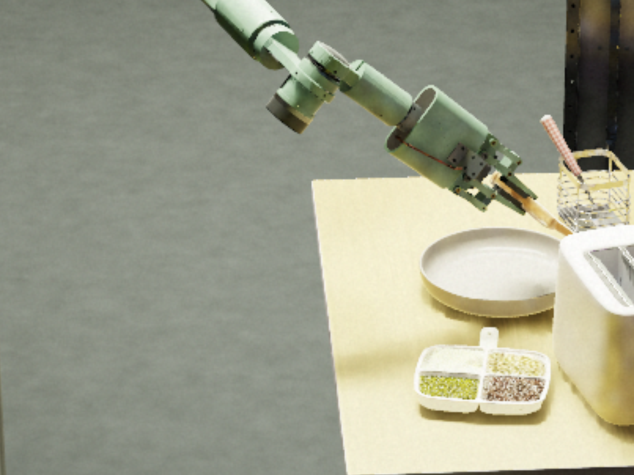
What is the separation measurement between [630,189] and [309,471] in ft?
3.268

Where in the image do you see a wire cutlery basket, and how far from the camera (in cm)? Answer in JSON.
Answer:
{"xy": [573, 220], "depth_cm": 459.7}

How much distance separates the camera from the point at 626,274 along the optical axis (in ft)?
13.907

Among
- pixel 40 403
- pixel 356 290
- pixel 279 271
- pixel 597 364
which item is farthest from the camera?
pixel 279 271

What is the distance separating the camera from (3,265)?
619.8 centimetres

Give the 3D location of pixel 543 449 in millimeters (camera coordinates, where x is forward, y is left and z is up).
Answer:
(4149, -270, -253)

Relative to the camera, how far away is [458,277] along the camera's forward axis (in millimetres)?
4530

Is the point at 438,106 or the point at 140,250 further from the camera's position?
the point at 140,250

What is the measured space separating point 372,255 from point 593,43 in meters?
0.681

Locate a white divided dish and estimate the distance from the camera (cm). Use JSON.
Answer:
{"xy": [485, 338], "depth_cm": 435.3}

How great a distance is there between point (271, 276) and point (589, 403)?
6.516 ft

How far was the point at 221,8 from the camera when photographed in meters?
4.369

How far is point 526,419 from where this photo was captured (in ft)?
13.821

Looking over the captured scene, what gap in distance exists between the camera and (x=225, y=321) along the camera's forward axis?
6.002 m

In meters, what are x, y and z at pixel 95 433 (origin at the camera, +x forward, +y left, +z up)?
(5.663, 0.361, -0.319)

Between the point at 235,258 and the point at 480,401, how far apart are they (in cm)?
205.0

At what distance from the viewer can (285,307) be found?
19.840 ft

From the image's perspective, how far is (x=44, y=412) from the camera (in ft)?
18.779

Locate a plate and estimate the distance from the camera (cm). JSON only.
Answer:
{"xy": [472, 271], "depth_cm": 454.6}

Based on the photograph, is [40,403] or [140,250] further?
[140,250]
